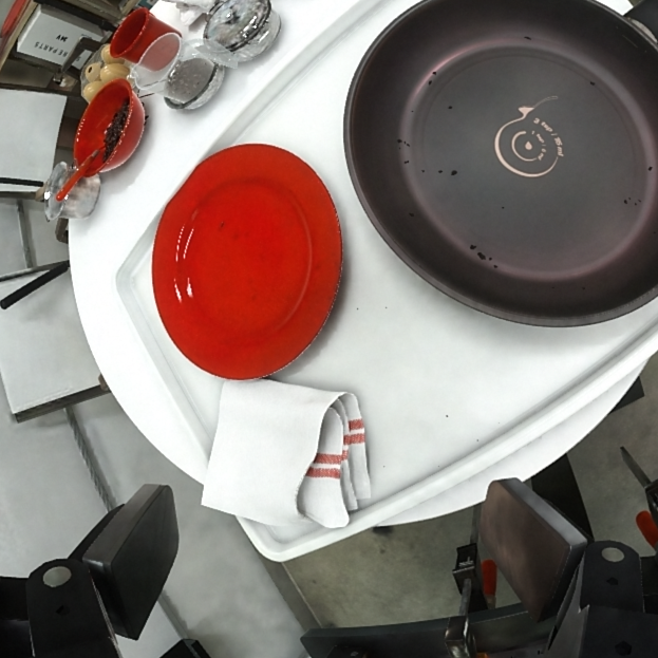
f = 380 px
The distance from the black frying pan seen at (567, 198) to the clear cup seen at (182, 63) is 42.4cm.
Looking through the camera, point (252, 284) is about 40.4cm away.
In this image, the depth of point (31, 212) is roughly 111.0cm.
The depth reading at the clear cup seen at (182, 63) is 35.0cm.
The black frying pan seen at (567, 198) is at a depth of 26.9cm.
